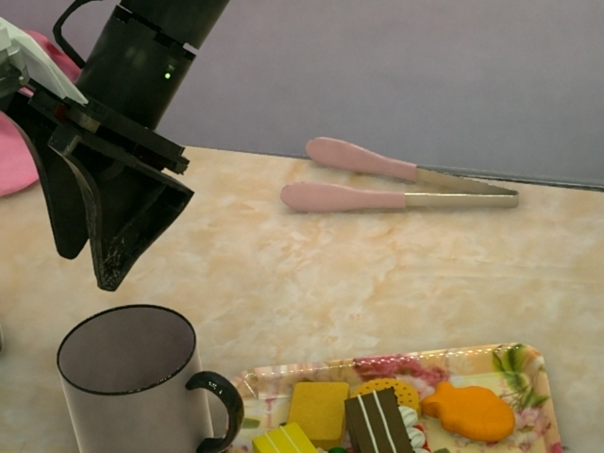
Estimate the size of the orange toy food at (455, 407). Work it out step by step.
Actual size ≈ 6.4 cm
Edge pixels: (422, 399), (515, 423)
Size in the image = √((515 - 422)² + (423 - 399)²) = 96 px
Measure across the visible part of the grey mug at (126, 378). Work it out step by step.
Actual size ≈ 10.3 cm
Edge pixels: (60, 378), (225, 378)
Size in the image = 225 - 60 = 165 px
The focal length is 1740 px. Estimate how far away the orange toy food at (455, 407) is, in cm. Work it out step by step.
Depth = focal length × actual size / size in the image = 1740 × 6.4 / 96 = 116.0 cm
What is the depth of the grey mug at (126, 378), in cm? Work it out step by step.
Depth = focal length × actual size / size in the image = 1740 × 10.3 / 165 = 108.6 cm
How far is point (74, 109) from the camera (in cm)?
101.6
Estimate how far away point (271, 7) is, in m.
1.44
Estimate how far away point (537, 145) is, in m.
1.42
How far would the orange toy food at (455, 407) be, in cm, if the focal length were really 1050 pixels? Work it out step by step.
Depth = focal length × actual size / size in the image = 1050 × 6.4 / 96 = 70.0 cm
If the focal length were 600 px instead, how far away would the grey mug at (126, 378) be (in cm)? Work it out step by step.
Depth = focal length × actual size / size in the image = 600 × 10.3 / 165 = 37.5 cm
